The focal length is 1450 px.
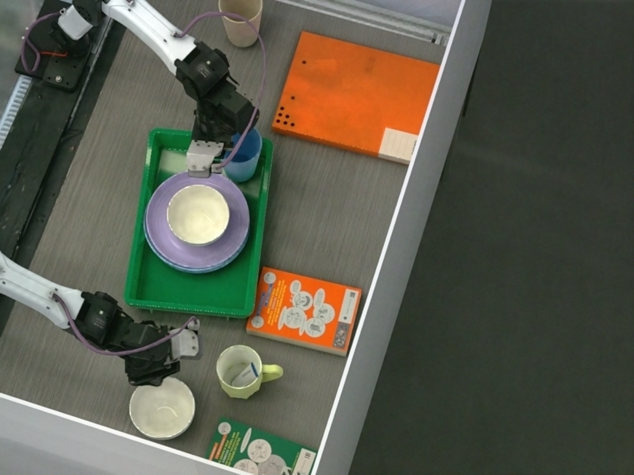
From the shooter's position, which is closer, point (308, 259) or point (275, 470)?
point (275, 470)

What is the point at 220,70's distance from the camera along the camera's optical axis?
254.5cm

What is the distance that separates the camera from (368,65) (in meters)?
2.98

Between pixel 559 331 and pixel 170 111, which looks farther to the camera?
pixel 559 331

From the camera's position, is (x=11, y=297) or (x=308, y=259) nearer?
(x=11, y=297)

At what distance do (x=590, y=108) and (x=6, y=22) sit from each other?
1.58 metres

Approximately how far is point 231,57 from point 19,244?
1.910ft

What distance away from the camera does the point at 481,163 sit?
374.7 cm

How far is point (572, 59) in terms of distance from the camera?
12.663 ft

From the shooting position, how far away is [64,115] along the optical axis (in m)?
2.94

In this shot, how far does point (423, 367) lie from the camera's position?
3547 millimetres

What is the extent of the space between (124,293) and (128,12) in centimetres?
53.9

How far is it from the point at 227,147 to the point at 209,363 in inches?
16.54

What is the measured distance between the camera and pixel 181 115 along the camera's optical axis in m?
2.95

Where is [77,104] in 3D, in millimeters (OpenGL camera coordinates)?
(-491, 273, -2971)

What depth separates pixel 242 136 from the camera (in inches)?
100.43

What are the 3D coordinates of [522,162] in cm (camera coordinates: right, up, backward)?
(53.1, 19.5, -374.9)
